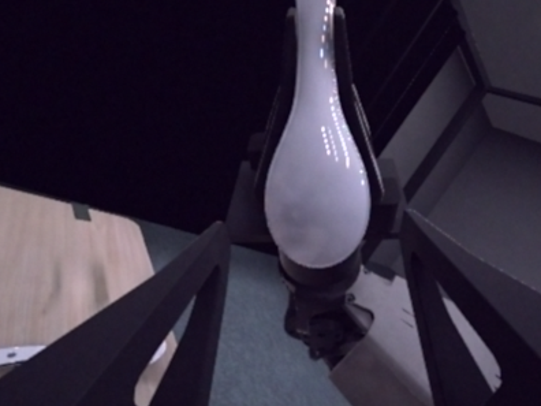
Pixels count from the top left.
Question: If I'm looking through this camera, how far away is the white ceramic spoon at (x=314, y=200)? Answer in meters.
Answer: Around 0.112 m

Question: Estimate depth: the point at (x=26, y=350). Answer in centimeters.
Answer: Around 28.9 cm

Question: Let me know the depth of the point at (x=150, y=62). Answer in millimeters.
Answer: Around 1194 mm

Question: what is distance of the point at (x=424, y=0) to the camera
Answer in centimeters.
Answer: Around 150.1 cm

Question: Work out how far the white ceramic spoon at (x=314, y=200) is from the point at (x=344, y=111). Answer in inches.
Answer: Around 1.6 in

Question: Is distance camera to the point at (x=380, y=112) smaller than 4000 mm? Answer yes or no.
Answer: Yes

